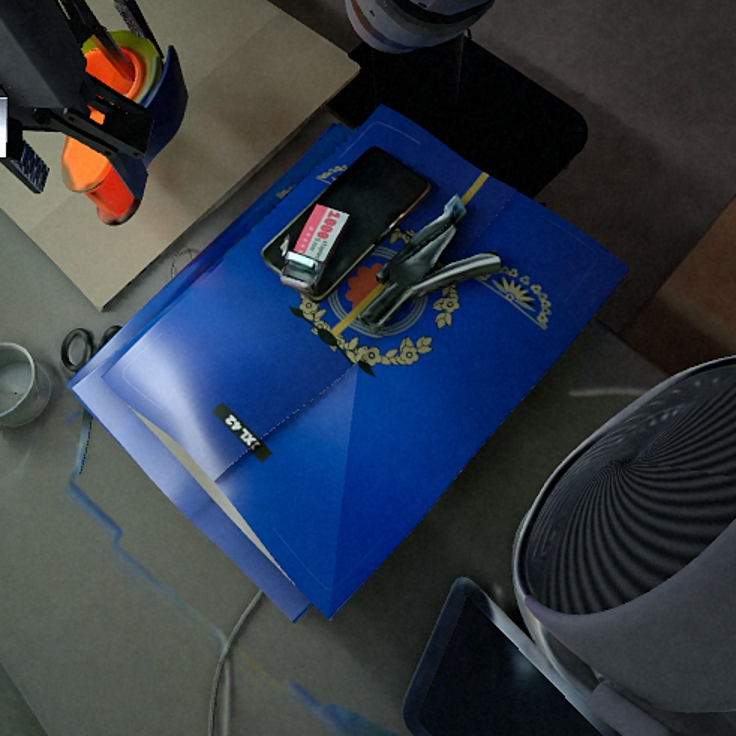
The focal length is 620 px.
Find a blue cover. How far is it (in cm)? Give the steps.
Position in the image: (221, 384)
Edge pixels: (214, 499), (504, 183)
Span in the image = √((504 − 214)² + (499 − 183)²) = 429 px
Real span ≈ 38.8 cm
Depth = focal length × real span / span in the image = 620 × 38.8 / 429 = 56.1 cm
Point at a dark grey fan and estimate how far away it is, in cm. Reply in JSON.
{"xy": [693, 573], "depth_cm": 25.7}
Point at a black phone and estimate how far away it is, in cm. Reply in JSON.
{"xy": [381, 200], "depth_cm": 57.4}
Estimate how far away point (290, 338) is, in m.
0.537
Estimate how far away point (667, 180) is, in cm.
144.6
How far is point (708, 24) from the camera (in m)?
1.569
